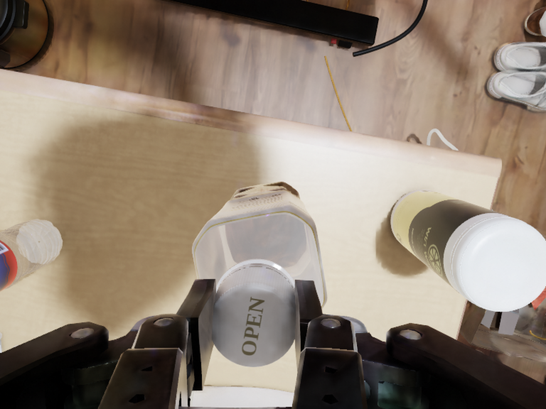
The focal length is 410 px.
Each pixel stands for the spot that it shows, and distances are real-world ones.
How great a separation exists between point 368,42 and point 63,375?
1234 mm

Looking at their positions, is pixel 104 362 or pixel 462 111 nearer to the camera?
pixel 104 362

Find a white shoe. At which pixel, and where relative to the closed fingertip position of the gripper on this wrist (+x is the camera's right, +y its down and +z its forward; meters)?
(505, 54), offset (0.691, -0.479, 1.057)

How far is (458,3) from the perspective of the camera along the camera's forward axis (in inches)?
48.89

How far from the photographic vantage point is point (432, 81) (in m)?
1.276

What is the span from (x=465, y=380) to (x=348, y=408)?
31mm

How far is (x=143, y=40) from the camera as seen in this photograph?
1.250 metres

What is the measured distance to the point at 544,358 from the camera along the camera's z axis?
1.088m

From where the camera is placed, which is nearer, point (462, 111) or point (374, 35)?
point (374, 35)

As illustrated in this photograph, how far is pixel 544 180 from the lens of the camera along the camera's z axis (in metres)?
1.326

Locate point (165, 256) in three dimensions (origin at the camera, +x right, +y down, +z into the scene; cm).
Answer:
(-14.9, 7.3, 57.1)

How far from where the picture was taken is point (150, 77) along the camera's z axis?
4.157ft

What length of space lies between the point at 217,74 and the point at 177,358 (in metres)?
1.273

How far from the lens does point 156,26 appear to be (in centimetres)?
124.4

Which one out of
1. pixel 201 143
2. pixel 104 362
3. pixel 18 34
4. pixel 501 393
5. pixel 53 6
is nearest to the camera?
pixel 501 393

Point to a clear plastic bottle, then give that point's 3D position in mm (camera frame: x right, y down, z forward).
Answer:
(43, 246), at (-286, 52, 512)

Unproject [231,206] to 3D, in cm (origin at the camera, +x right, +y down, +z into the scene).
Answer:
(-2.4, 0.1, 24.0)

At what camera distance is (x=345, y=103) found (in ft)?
4.212
